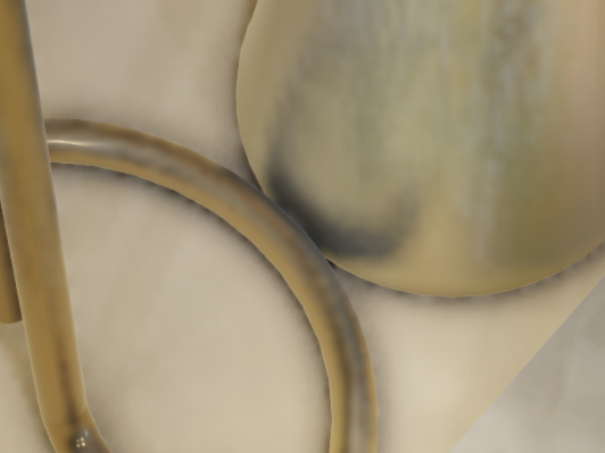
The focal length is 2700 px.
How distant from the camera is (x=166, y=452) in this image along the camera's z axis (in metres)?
0.564

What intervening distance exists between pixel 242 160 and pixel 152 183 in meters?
0.021

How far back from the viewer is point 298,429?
0.567 m

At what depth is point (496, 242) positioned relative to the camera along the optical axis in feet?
1.861

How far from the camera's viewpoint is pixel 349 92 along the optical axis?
549mm

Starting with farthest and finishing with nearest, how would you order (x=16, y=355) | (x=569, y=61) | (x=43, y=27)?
(x=43, y=27), (x=16, y=355), (x=569, y=61)

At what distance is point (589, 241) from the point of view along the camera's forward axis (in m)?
0.579

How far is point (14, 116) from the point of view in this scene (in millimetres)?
447

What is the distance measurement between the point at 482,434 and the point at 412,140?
2.57 inches

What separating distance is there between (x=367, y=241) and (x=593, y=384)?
0.186 feet

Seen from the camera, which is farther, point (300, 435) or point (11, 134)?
point (300, 435)

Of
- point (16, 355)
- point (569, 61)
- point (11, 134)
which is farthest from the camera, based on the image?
point (16, 355)

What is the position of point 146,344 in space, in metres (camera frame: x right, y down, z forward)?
(-0.033, 0.025, 0.577)

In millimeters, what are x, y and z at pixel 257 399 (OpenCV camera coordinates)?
(-9, 36, 570)

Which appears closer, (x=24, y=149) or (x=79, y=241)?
(x=24, y=149)

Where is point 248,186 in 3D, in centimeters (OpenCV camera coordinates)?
(-1.2, -0.9, 58.2)

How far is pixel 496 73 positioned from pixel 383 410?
8.0 cm

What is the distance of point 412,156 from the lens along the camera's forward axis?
0.552 meters

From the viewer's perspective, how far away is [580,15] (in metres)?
0.531

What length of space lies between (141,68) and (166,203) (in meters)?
0.036

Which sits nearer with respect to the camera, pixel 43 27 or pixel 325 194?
pixel 325 194

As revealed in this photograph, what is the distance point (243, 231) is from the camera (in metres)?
0.582

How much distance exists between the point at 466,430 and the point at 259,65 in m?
0.090
